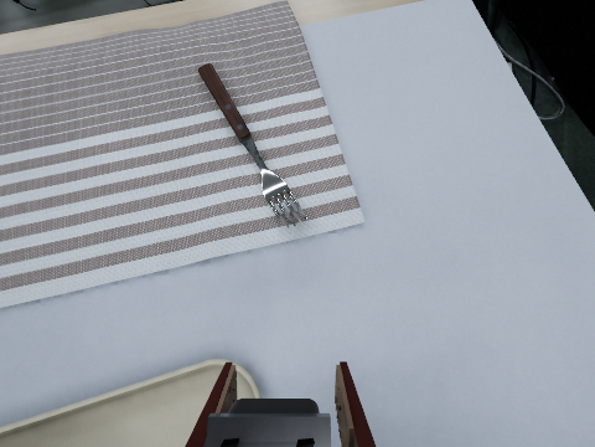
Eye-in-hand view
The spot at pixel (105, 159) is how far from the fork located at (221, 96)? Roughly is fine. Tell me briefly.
It comes to 13 cm.
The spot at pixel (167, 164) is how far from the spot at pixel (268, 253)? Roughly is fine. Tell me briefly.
It comes to 13 cm.
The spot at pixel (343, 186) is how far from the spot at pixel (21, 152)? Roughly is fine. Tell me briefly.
It comes to 32 cm.
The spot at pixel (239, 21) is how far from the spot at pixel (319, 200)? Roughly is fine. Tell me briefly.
It comes to 24 cm.
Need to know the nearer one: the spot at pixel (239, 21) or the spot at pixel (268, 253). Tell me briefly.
The spot at pixel (268, 253) is closest.
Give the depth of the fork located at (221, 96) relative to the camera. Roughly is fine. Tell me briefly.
It's about 29 cm away.
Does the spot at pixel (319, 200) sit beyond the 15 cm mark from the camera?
Yes.
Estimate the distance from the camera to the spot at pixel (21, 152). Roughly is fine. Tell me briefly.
I'd estimate 29 cm.
